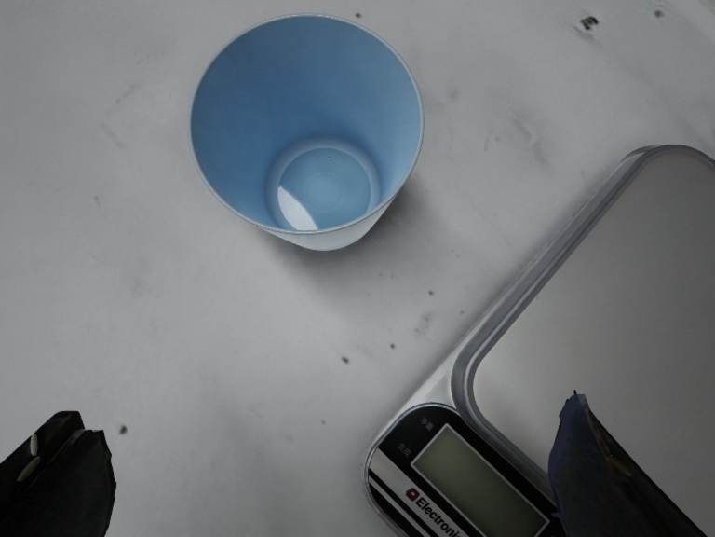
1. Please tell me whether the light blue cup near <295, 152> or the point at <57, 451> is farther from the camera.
The light blue cup near <295, 152>.
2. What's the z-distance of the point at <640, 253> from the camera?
About 19.2 cm.
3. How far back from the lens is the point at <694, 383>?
About 18.5 cm.
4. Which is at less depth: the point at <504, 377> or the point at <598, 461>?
The point at <598, 461>.
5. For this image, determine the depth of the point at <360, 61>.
About 17.6 cm.
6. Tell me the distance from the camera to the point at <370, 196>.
About 23.2 cm.
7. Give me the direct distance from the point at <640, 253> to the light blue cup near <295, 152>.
About 15.5 cm.
